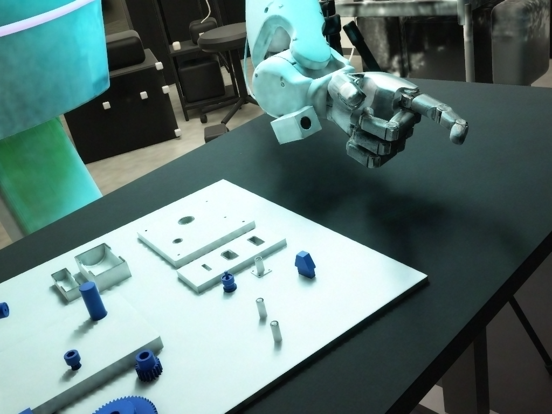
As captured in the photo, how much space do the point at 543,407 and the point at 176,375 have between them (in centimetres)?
108.4

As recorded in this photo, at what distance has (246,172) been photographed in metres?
0.897

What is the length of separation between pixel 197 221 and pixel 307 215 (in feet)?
0.449

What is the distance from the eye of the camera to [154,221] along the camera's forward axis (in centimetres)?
79.7

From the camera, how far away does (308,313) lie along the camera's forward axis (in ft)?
1.854

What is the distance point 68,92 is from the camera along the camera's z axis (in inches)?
32.92

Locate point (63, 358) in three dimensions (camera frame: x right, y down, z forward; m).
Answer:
(-0.195, 0.138, 0.555)

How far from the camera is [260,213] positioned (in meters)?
0.761

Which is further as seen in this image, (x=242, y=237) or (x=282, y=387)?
(x=242, y=237)

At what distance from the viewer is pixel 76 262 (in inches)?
28.07

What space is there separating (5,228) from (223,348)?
0.659 m

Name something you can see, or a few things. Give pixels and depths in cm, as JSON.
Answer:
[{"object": "small blue fastener", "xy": [70, 356], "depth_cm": 53.8}, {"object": "blue medium peg", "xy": [93, 303], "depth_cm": 59.0}, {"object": "small blue toothed cylinder", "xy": [149, 371], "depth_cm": 52.2}, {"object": "blue short cylinder", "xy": [226, 282], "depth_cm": 61.4}, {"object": "blue small block", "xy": [306, 266], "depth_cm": 60.6}]

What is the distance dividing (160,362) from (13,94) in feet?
1.442

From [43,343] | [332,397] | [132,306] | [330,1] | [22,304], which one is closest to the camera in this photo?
[332,397]

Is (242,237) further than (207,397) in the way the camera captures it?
Yes

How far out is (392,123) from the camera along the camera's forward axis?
65.4cm

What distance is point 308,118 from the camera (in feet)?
2.354

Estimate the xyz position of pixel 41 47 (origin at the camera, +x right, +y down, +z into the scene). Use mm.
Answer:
(-298, -202, 771)
